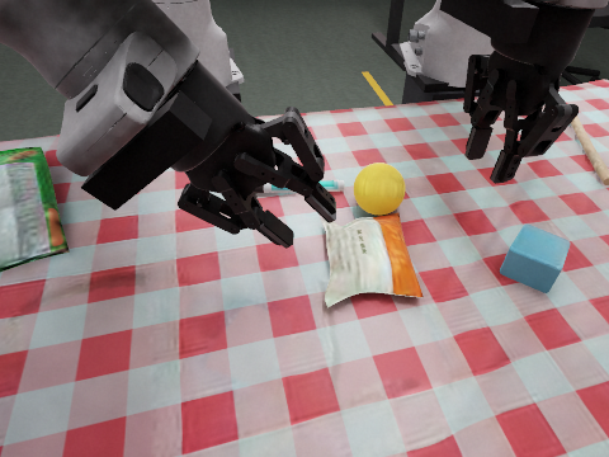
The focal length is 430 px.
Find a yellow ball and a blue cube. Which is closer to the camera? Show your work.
Yellow ball: pixel (378, 183), depth ≈ 48.9 cm
Blue cube: pixel (534, 250), depth ≈ 44.2 cm
Compare the depths: 44.2 < 48.9
Closer: blue cube
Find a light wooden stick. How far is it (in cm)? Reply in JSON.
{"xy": [582, 139], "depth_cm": 68.3}
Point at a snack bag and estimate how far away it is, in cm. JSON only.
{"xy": [8, 236], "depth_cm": 44.1}
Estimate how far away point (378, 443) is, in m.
0.33
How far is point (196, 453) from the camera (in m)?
0.32
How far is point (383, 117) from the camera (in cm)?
71.5
